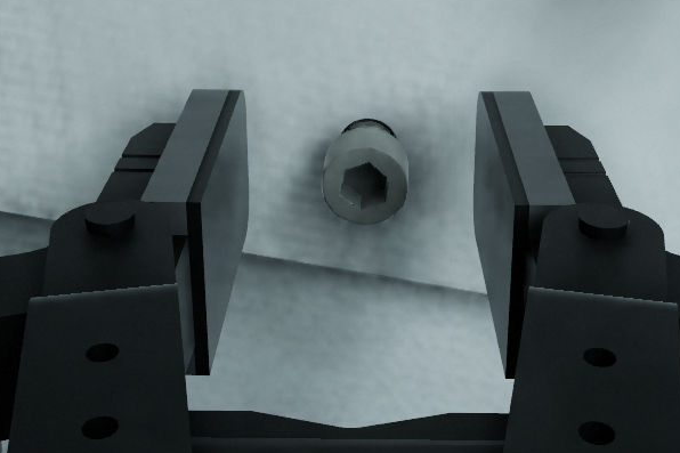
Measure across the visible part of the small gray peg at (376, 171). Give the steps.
Physical size ~ 1.2 cm
Opposite edges: (322, 171), (408, 171)
Size in the image = 408 - 322 = 86 px
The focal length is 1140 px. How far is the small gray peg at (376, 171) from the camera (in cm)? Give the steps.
Depth = focal length * physical size / size in the image = 1140 * 1.2 / 86 = 15.9 cm
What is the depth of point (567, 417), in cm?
7.9
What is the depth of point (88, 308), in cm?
9.2
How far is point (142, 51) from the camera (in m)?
0.172
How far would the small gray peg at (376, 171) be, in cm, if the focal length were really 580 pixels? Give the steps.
Depth = focal length * physical size / size in the image = 580 * 1.2 / 86 = 8.1 cm
